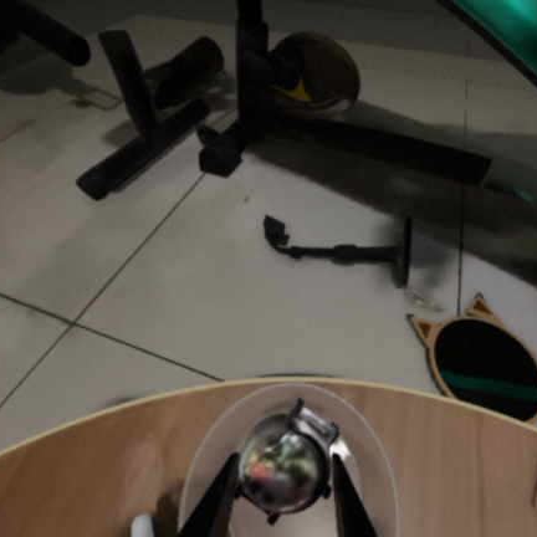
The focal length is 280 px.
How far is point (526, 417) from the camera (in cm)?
36.9
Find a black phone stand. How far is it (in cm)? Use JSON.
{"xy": [346, 254], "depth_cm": 49.2}
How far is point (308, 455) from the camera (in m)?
0.083
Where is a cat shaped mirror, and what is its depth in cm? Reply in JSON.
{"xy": [512, 389], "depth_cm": 39.0}
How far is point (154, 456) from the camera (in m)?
0.124
